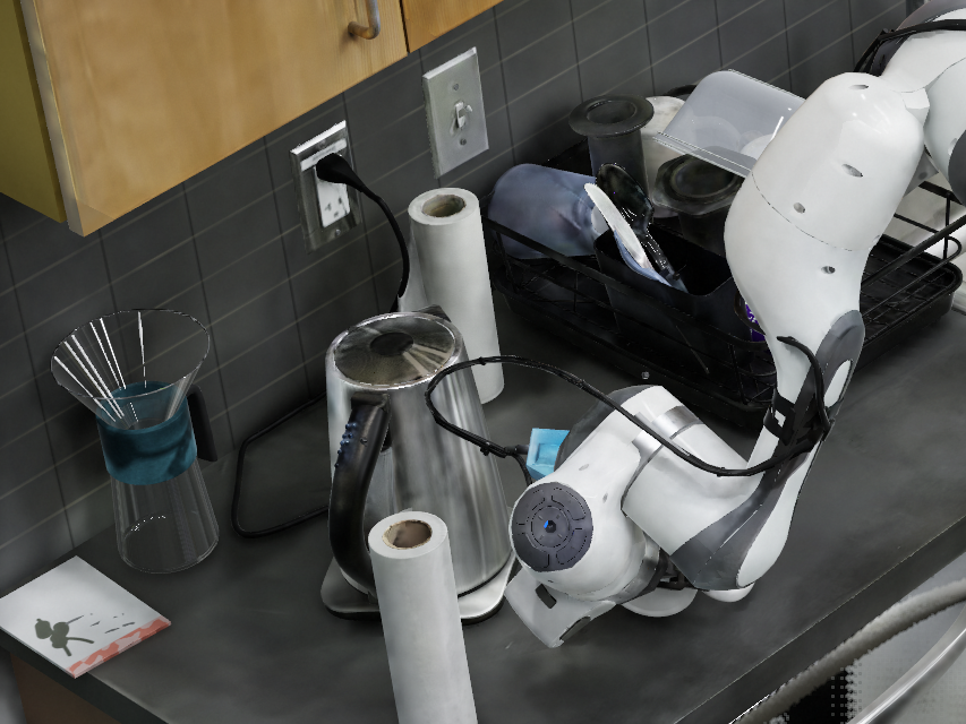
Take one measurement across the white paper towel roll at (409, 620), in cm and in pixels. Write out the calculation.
Actual span ≈ 6.3 cm
Edges: (382, 625), (459, 613)
Span in the image = √((459 − 382)² + (625 − 613)²) = 78 px
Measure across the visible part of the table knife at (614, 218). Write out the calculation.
Actual span ≈ 9.2 cm
Edges: (591, 184), (647, 267)
Span in the image = √((647 − 591)² + (267 − 184)²) = 100 px
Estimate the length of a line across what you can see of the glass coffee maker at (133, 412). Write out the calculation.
Actual span ≈ 23.6 cm
Edges: (126, 310), (146, 572)
Span in the image = √((146 − 126)² + (572 − 310)²) = 263 px
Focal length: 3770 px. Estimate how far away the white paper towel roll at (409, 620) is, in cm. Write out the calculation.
Depth = focal length × actual span / span in the image = 3770 × 6.3 / 78 = 304.5 cm
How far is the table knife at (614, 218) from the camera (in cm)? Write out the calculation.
Depth = focal length × actual span / span in the image = 3770 × 9.2 / 100 = 346.8 cm
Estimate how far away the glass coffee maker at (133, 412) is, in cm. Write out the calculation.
Depth = focal length × actual span / span in the image = 3770 × 23.6 / 263 = 338.3 cm
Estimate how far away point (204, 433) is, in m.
3.42
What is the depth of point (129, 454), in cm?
332.0
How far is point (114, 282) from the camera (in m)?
3.36
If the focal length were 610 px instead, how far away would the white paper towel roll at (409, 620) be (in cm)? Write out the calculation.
Depth = focal length × actual span / span in the image = 610 × 6.3 / 78 = 49.3 cm
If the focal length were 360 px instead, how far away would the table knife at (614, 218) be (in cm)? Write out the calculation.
Depth = focal length × actual span / span in the image = 360 × 9.2 / 100 = 33.1 cm
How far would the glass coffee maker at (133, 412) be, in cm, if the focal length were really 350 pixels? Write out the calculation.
Depth = focal length × actual span / span in the image = 350 × 23.6 / 263 = 31.4 cm
